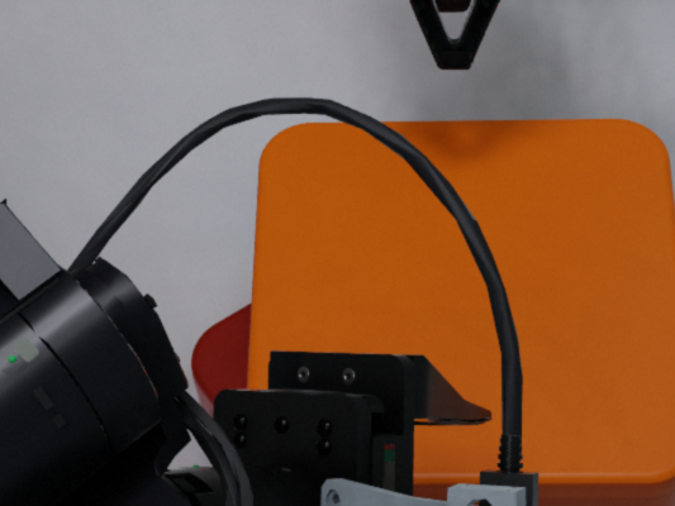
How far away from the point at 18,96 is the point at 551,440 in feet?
1.360

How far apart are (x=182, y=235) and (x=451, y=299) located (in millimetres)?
223

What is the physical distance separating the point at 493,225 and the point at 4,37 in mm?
371

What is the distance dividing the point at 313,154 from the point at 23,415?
0.369 metres

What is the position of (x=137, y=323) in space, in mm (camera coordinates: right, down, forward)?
(-51, 18, 449)

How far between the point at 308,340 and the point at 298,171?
8.8 centimetres

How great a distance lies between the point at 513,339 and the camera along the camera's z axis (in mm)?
522

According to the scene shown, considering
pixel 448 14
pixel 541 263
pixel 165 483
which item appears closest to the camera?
pixel 165 483

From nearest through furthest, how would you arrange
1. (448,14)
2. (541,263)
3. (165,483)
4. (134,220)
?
(165,483) → (541,263) → (134,220) → (448,14)

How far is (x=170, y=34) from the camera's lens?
3.255 feet

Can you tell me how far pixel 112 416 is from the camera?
0.438m

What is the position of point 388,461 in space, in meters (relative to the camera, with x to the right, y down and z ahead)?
(0.016, 0.065, 0.547)

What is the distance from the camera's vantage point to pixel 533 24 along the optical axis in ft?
3.230

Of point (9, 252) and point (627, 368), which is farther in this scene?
point (627, 368)

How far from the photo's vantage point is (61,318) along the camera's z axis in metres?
0.433

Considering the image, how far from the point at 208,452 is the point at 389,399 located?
0.098 meters

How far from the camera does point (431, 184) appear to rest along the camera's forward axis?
529 millimetres

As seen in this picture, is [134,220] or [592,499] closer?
[592,499]

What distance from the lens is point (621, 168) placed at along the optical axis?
767 mm

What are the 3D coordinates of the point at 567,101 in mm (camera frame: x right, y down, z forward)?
(125, -82, 952)

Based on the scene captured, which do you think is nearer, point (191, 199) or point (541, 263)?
point (541, 263)

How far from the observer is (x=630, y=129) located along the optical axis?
2.555 feet

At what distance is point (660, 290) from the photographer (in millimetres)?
731
